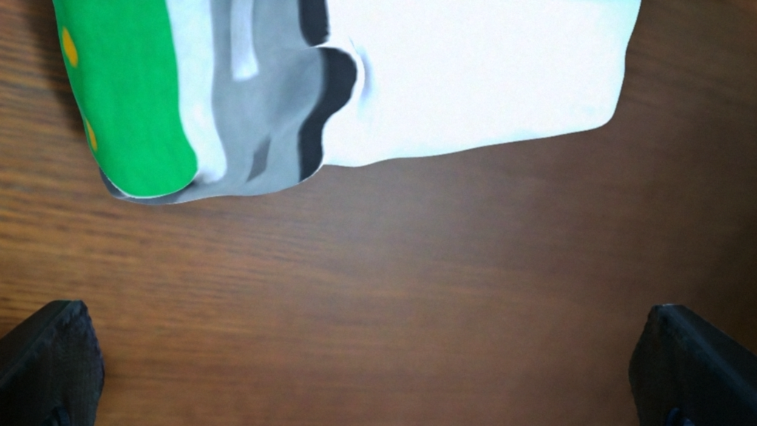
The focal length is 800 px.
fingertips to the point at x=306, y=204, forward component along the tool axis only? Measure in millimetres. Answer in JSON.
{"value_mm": 115}
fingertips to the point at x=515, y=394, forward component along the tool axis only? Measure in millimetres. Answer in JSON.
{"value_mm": 146}
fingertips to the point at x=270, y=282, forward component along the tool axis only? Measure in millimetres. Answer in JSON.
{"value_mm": 110}
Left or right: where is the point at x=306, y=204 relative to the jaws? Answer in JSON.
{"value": "left"}
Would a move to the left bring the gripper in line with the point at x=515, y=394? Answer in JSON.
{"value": false}
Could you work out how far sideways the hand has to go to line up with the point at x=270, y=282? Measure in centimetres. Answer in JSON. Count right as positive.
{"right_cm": -3.2}
